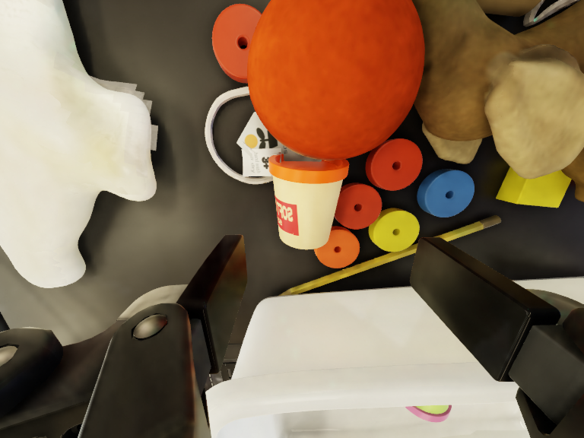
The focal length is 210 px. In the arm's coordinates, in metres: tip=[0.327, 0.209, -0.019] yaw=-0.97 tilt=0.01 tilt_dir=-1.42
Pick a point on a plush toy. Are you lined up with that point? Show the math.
Plush toy: pixel (313, 71)
Going straight down, the gripper lands at: (315, 214)
Error right in the picture ≈ -0.007 m
Error up in the picture ≈ 0.066 m
Picture right, in the arm's axes = (cos(yaw), sin(yaw)) = (cos(-0.97), sin(-0.97)) = (0.565, -0.825)
Picture up, in the arm's axes = (-sin(yaw), cos(yaw)) = (0.825, 0.565)
Move = error right · picture right + error up · picture up = -0.007 · (0.565, -0.825) + 0.066 · (0.825, 0.565) = (0.050, 0.043) m
New position = tip + move = (0.327, 0.209) + (0.050, 0.043) = (0.377, 0.252) m
Length of the move = √(0.050² + 0.043²) = 0.066 m
Lined up (within 0.02 m)? 0.066 ≥ 0.02, so no
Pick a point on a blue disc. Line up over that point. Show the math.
Blue disc: pixel (459, 186)
Going straight down, the gripper lands at: (315, 214)
Error right in the picture ≈ 0.107 m
Error up in the picture ≈ 0.011 m
Picture right, in the arm's axes = (cos(yaw), sin(yaw)) = (cos(-0.97), sin(-0.97)) = (0.565, -0.825)
Picture up, in the arm's axes = (-sin(yaw), cos(yaw)) = (0.825, 0.565)
Move = error right · picture right + error up · picture up = 0.107 · (0.565, -0.825) + 0.011 · (0.825, 0.565) = (0.070, -0.082) m
New position = tip + move = (0.327, 0.209) + (0.070, -0.082) = (0.397, 0.127) m
Length of the move = √(0.070² + (-0.082)²) = 0.108 m
Lined up before the move (within 0.02 m)? 0.108 ≥ 0.02, so no
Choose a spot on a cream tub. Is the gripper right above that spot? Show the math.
Cream tub: pixel (299, 204)
Going straight down, the gripper lands at: (315, 214)
Error right in the picture ≈ -0.010 m
Error up in the picture ≈ 0.007 m
Picture right, in the arm's axes = (cos(yaw), sin(yaw)) = (cos(-0.97), sin(-0.97)) = (0.565, -0.825)
Picture up, in the arm's axes = (-sin(yaw), cos(yaw)) = (0.825, 0.565)
Move = error right · picture right + error up · picture up = -0.010 · (0.565, -0.825) + 0.007 · (0.825, 0.565) = (0.000, 0.012) m
New position = tip + move = (0.327, 0.209) + (0.000, 0.012) = (0.327, 0.221) m
Length of the move = √(0.000² + 0.012²) = 0.012 m
Lined up (within 0.02 m)? 0.012 < 0.02, so yes
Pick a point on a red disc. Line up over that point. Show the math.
Red disc: pixel (396, 169)
Going straight down, the gripper lands at: (315, 214)
Error right in the picture ≈ 0.059 m
Error up in the picture ≈ 0.023 m
Picture right, in the arm's axes = (cos(yaw), sin(yaw)) = (cos(-0.97), sin(-0.97)) = (0.565, -0.825)
Picture up, in the arm's axes = (-sin(yaw), cos(yaw)) = (0.825, 0.565)
Move = error right · picture right + error up · picture up = 0.059 · (0.565, -0.825) + 0.023 · (0.825, 0.565) = (0.052, -0.036) m
New position = tip + move = (0.327, 0.209) + (0.052, -0.036) = (0.379, 0.173) m
Length of the move = √(0.052² + (-0.036)²) = 0.063 m
Lined up before the move (within 0.02 m)? 0.063 ≥ 0.02, so no
